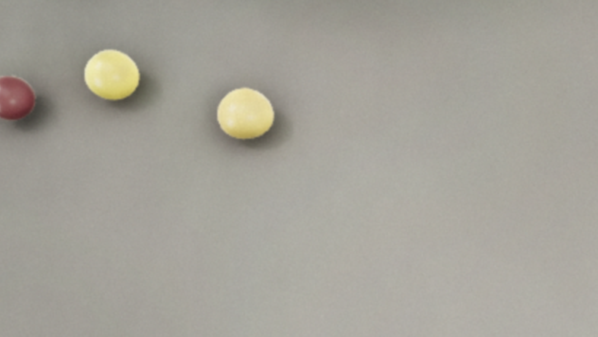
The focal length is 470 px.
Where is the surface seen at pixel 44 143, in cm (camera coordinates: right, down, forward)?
(-7.6, -0.7, 14.4)

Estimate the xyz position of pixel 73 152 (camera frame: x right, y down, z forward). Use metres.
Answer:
(-0.067, -0.004, 0.142)

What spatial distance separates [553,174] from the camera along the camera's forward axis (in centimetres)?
12.9

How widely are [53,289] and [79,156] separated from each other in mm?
39

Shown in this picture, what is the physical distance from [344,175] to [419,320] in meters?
0.044

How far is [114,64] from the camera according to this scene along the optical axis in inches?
5.53

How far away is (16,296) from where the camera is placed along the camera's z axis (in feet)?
0.402

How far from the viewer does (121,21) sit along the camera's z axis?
0.539 feet

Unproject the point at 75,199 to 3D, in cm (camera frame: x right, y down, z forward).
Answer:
(-6.3, 0.9, 13.5)

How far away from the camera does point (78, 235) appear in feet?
0.425

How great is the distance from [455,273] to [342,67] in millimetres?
72

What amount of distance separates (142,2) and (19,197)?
77 mm

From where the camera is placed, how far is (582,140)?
134 mm

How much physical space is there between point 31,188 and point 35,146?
0.014 meters

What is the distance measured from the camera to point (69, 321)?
0.119 metres

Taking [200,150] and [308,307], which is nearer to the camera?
[308,307]

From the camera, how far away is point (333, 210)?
5.05 inches

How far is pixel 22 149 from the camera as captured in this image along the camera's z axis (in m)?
0.143
